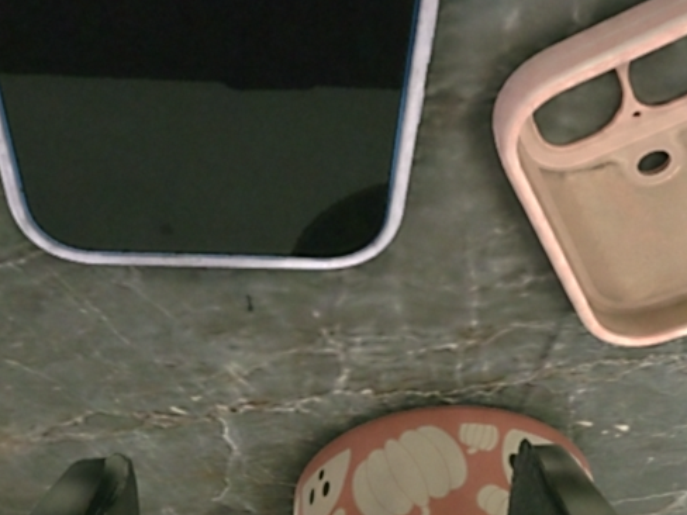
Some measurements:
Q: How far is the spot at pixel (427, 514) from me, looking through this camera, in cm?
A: 19.6 centimetres
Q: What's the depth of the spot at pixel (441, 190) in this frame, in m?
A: 0.182 metres
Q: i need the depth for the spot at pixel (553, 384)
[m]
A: 0.221 metres
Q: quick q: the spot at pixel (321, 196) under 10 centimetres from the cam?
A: no
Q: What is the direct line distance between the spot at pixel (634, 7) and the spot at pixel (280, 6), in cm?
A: 5.9 centimetres
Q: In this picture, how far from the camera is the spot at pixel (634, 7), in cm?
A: 15.3 centimetres
